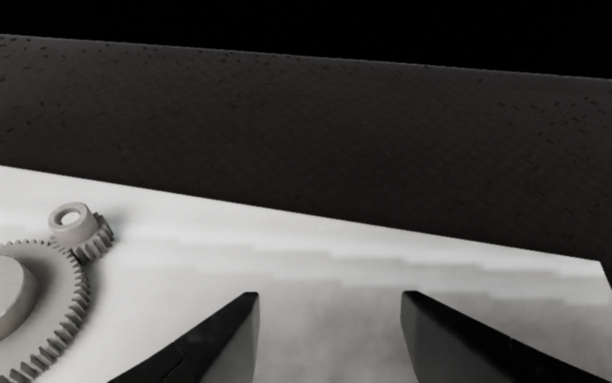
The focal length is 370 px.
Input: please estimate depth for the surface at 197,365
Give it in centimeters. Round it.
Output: 6 centimeters
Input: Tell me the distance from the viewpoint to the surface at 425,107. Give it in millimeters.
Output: 263 millimeters
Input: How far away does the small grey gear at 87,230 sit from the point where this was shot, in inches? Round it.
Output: 6 inches
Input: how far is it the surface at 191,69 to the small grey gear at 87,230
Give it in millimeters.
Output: 175 millimeters
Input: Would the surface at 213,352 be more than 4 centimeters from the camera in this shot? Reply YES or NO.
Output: YES
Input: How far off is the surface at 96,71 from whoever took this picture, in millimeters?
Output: 285 millimeters
